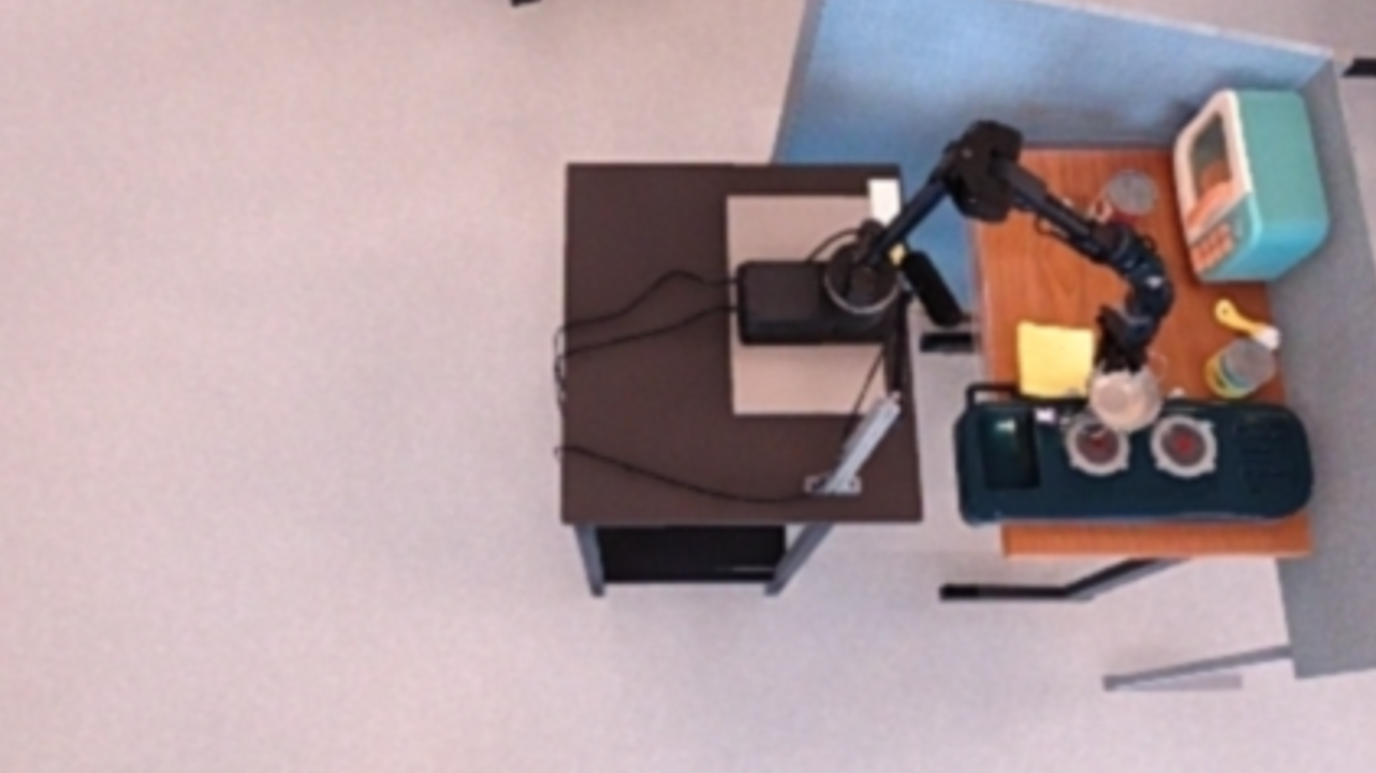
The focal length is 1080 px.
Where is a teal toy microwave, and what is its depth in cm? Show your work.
Position in the image: (1234, 174)
Opposite edges: (1233, 91), (1265, 280)
Span in pixels = sqrt((1265 - 1233)^2 + (280 - 91)^2) = 192 px
True span: about 25.2 cm
Distance = focal length * true span / span in pixels = 1080 * 25.2 / 192 = 141.8 cm
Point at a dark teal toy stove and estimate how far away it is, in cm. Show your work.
Position in the image: (1051, 458)
Opposite edges: (955, 454), (1310, 454)
Span in pixels = 1310 - 955 = 355 px
True span: about 46.2 cm
Distance = focal length * true span / span in pixels = 1080 * 46.2 / 355 = 140.6 cm
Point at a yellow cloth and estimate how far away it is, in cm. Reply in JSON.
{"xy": [1054, 353], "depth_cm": 146.2}
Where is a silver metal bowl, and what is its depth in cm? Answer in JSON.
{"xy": [1126, 402], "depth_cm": 138.2}
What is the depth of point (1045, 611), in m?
2.099
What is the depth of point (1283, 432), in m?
1.404
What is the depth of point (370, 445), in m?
2.161
